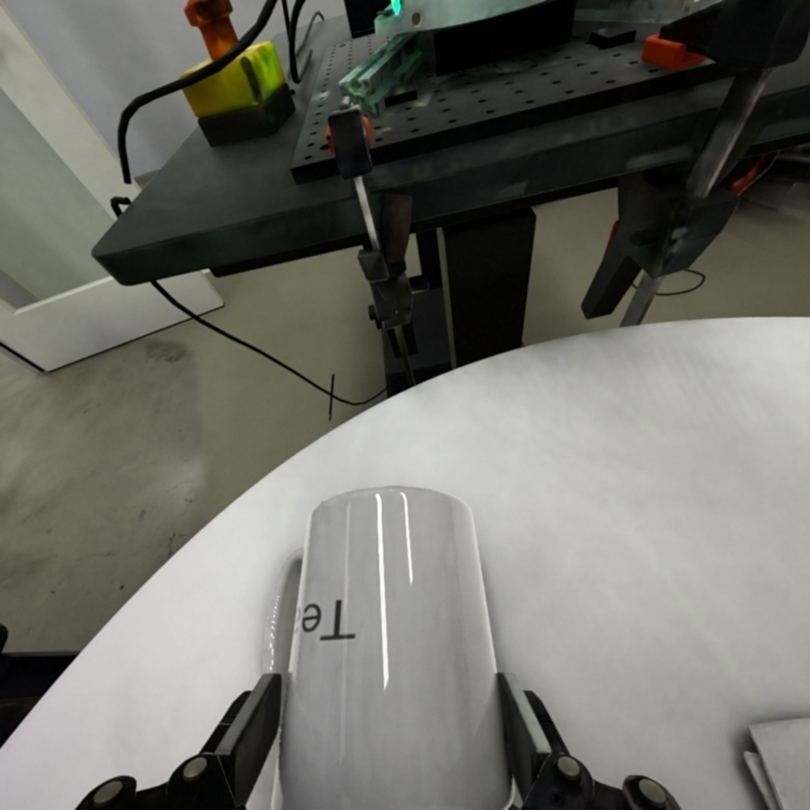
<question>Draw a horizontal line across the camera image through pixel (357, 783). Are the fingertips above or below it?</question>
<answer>Above.</answer>
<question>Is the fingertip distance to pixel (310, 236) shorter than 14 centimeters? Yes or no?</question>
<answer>No.</answer>
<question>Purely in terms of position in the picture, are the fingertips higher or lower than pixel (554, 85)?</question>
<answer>Lower.</answer>
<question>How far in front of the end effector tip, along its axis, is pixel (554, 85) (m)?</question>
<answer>Around 0.047 meters.</answer>
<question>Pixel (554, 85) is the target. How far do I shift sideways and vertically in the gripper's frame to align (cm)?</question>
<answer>Right: 10.8 centimeters; up: 34.4 centimeters.</answer>
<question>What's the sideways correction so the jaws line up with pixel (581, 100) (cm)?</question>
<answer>Right: 11.8 centimeters.</answer>
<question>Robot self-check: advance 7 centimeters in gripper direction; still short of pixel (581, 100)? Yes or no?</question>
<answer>No.</answer>
